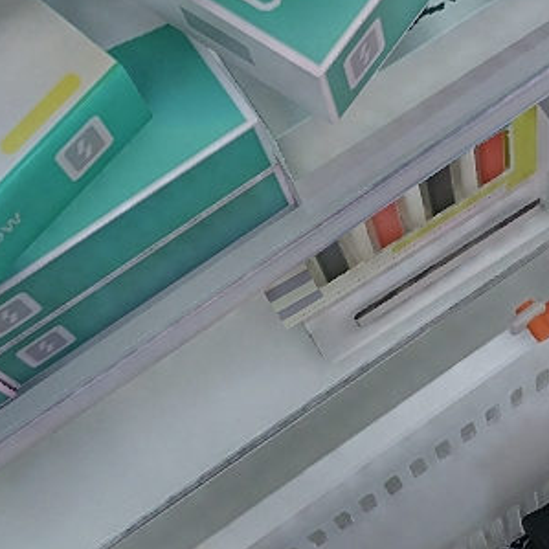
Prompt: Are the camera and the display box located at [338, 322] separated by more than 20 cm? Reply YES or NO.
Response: YES

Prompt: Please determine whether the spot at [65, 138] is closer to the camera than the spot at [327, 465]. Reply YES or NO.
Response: YES

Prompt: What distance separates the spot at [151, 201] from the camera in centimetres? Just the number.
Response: 36.8

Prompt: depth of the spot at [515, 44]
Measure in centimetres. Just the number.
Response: 39.8

